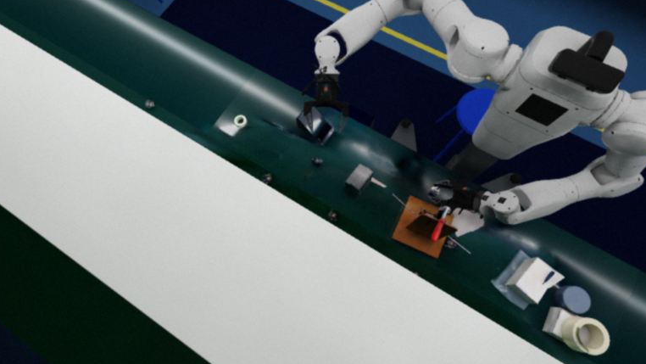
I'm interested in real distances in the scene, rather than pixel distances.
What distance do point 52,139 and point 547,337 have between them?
5.332ft

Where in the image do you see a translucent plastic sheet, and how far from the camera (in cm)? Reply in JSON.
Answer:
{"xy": [517, 263], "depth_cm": 120.2}

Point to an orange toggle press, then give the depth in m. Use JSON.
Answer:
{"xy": [413, 229], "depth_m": 1.205}

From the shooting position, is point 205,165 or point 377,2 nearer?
point 205,165

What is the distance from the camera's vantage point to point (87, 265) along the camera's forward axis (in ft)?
2.354

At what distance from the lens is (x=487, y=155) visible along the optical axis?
3.840 ft

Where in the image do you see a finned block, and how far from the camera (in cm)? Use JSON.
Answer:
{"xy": [364, 172], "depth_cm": 121.0}

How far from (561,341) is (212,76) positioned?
172.5 cm

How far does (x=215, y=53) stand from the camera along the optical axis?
154.5cm

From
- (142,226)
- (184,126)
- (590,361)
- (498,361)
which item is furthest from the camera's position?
(184,126)

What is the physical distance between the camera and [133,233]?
737mm

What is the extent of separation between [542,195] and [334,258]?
2.401 feet

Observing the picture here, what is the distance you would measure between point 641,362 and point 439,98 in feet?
5.526

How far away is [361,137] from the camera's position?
1385mm

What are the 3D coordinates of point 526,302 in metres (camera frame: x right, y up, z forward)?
(0.722, -0.430, 1.152)

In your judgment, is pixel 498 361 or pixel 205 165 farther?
pixel 205 165

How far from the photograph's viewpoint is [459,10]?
2.881 feet

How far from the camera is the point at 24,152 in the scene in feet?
2.664

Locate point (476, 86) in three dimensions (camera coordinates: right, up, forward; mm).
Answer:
(1051, 643, 2287)

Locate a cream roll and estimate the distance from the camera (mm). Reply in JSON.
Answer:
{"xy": [567, 330], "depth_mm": 1049}

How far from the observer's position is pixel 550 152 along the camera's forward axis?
211.5 centimetres
